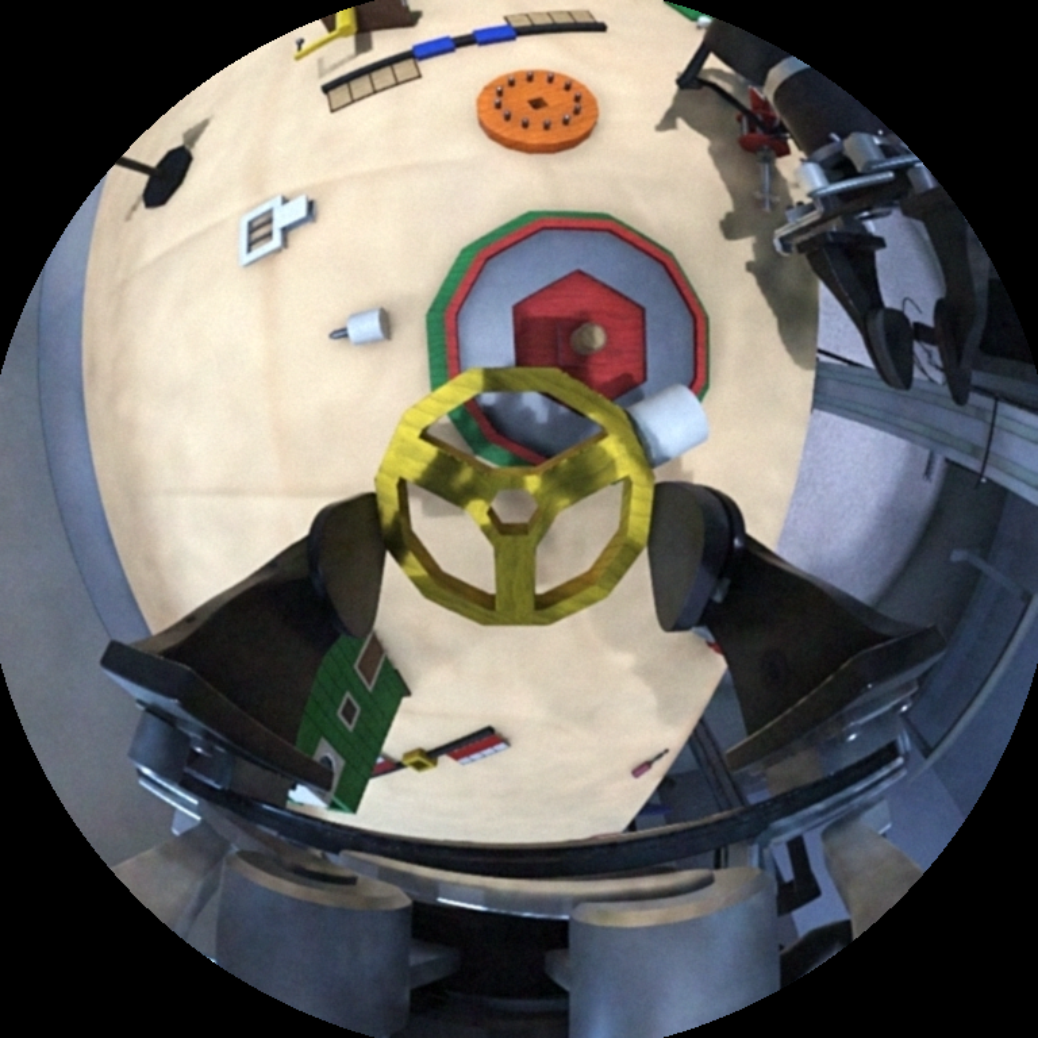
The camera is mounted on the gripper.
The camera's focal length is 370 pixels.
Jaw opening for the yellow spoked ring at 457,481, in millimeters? To grasp the yellow spoked ring at 457,481, the gripper must open about 83 mm.
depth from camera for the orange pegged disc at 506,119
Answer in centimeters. The orange pegged disc at 506,119 lies at roughly 12.9 cm from the camera.
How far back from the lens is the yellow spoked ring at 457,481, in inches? The yellow spoked ring at 457,481 appears at a camera distance of 4.2 in.
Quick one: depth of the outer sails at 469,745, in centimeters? The outer sails at 469,745 lies at roughly 33.0 cm from the camera.
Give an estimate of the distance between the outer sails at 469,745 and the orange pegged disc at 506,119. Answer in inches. The Euclidean distance from the outer sails at 469,745 to the orange pegged disc at 506,119 measures 20.2 in.
